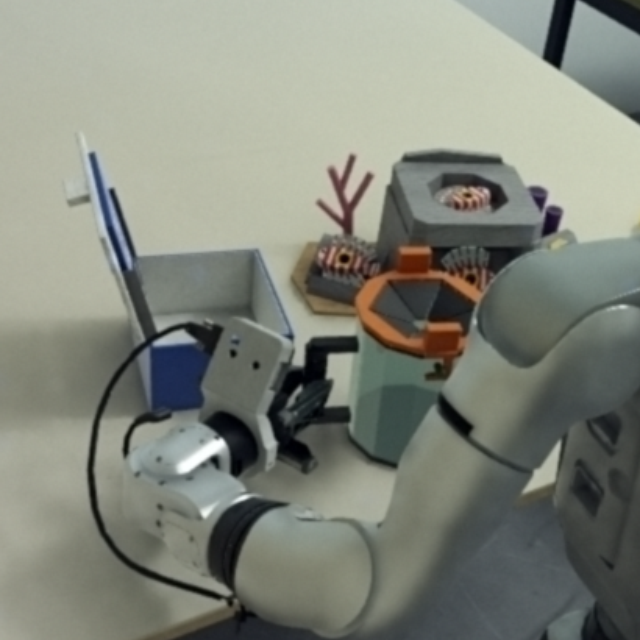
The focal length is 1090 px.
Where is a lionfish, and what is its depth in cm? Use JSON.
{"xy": [344, 247], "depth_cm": 106.3}
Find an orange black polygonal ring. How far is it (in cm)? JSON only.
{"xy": [392, 320], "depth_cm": 84.1}
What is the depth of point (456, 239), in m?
1.017
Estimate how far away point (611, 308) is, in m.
0.539
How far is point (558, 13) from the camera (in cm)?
206.6
